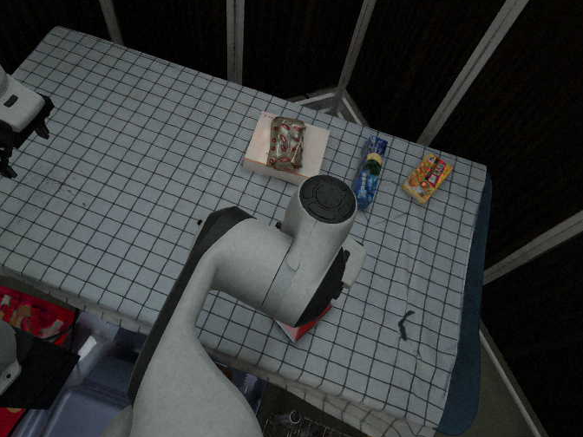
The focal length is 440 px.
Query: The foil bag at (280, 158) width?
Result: The width of the foil bag at (280, 158) is 0.089 meters.
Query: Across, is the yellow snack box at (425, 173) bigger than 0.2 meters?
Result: no
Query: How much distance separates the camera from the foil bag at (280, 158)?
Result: Seen from the camera, the foil bag at (280, 158) lies at a depth of 1.148 meters.
